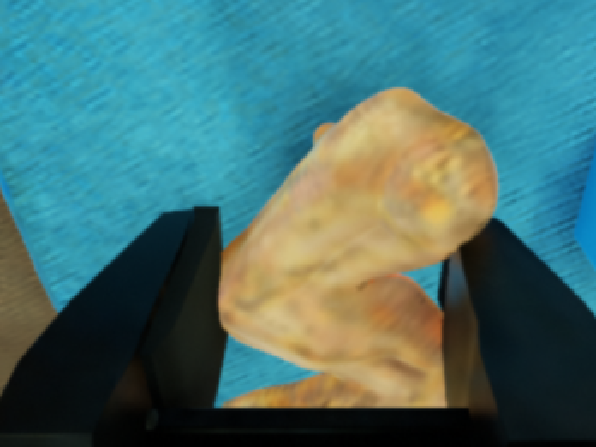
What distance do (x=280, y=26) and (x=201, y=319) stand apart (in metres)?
0.060

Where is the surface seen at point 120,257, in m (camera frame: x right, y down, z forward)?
(-0.026, 0.005, 0.081)

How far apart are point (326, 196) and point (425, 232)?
0.015 metres

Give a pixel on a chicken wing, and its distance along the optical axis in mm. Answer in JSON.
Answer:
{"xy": [382, 206], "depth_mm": 79}

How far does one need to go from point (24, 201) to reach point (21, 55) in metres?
0.036

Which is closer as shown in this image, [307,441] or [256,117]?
[307,441]

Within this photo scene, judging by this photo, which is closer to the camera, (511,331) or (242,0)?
(511,331)

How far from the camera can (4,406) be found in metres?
0.059

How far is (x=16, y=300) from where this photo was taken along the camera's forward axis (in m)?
0.155

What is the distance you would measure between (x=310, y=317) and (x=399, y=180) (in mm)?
30

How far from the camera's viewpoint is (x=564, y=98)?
11.1 cm

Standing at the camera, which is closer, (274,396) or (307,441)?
(307,441)

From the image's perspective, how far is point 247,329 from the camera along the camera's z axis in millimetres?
95

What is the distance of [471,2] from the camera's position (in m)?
0.102

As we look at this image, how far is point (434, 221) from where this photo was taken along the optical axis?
0.247ft

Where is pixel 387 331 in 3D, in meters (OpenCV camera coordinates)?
(0.016, 0.019, 0.095)

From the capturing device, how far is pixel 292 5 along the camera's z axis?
0.105 meters

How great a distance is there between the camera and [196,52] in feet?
0.365
